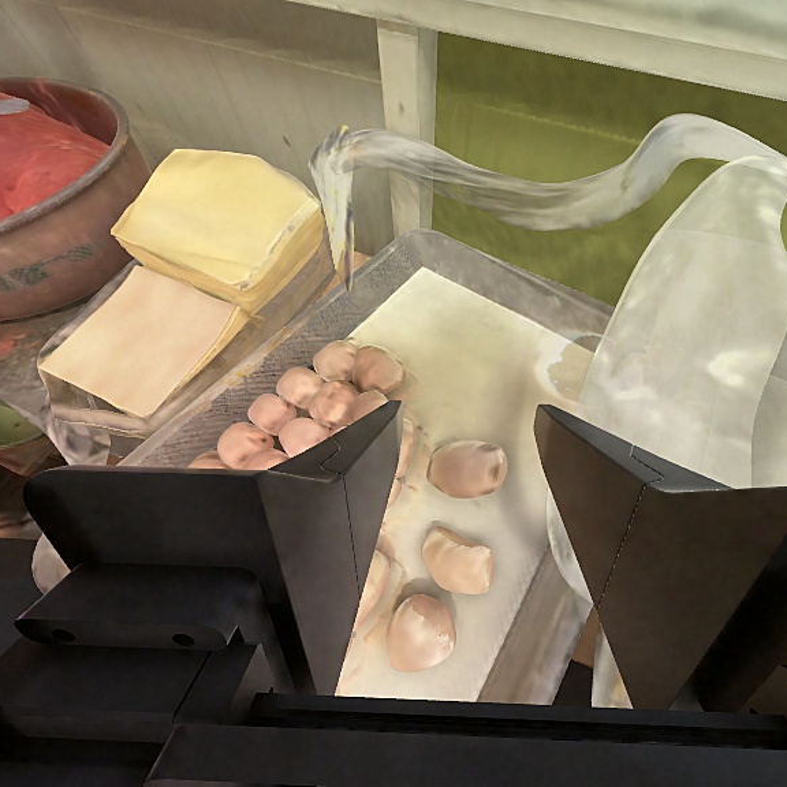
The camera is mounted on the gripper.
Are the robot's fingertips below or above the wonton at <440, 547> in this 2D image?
The robot's fingertips appear above the wonton at <440, 547> in the 2D image.

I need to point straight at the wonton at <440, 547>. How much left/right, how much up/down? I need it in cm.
Depth aside, aligning with the wonton at <440, 547> needs a move of 0.9 centimeters left and 10.3 centimeters down.

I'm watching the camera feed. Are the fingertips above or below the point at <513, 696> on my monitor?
In the picture, the fingertips are above the point at <513, 696>.

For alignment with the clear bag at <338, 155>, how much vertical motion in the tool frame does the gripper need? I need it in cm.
The gripper's vertical error to the clear bag at <338, 155>, expressed in its own frame, is 10.8 centimeters up.

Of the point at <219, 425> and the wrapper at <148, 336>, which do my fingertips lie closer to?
Of the point at <219, 425> and the wrapper at <148, 336>, the manipulator's fingertips sit nearer to the point at <219, 425>.

